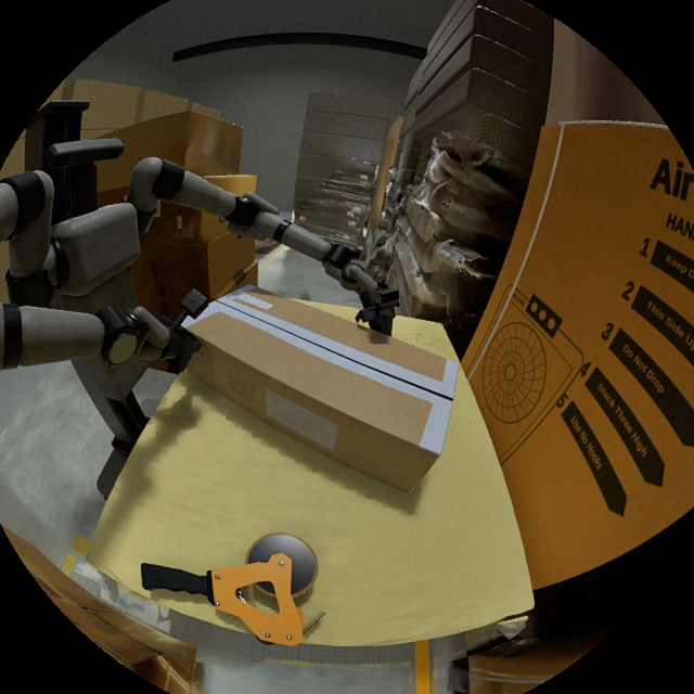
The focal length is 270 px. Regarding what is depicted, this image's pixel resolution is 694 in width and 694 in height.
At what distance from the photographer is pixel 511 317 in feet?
1.912

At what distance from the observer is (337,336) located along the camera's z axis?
570 mm

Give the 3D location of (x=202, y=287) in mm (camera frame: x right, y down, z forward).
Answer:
(-582, -238, 954)

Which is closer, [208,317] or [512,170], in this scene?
[208,317]

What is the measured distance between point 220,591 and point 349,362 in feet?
1.440

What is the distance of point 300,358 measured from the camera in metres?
0.493

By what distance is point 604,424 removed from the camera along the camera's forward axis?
27.8 centimetres

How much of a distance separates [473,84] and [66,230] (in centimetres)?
126.5

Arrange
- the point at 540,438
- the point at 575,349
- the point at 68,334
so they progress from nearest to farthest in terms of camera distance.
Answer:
the point at 68,334 < the point at 575,349 < the point at 540,438

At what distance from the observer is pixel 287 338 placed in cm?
53.6

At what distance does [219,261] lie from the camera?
994 mm

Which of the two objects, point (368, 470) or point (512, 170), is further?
point (512, 170)

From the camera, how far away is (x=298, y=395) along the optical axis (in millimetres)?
432

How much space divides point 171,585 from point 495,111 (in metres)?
1.531

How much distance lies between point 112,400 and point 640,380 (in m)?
1.114

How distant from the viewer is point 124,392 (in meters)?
0.458

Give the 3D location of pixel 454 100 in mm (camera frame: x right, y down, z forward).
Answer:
(460, -1052, 732)

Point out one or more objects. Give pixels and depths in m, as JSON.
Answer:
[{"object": "brown cardboard box", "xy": [372, 407], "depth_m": 0.423}, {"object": "orange tape dispenser gun", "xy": [282, 569], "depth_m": 0.259}]
